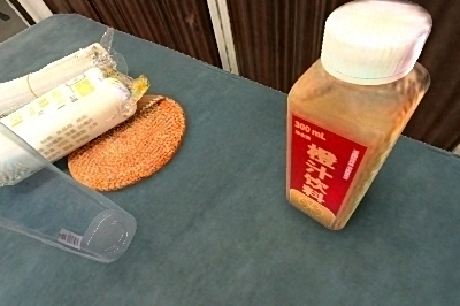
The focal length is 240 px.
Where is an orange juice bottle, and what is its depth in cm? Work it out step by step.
Location: (344, 159)
Edges: (288, 95), (388, 154)
Apparent size = sqrt((388 - 288)**2 + (154 - 95)**2) = 116 px
True size ~ 5.7 cm
Depth = focal length * true size / apparent size = 240 * 5.7 / 116 = 11.8 cm
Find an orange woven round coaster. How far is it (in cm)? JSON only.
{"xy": [129, 155], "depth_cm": 28.8}
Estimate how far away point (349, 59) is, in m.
0.097
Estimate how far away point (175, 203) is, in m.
0.250
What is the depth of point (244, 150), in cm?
27.4
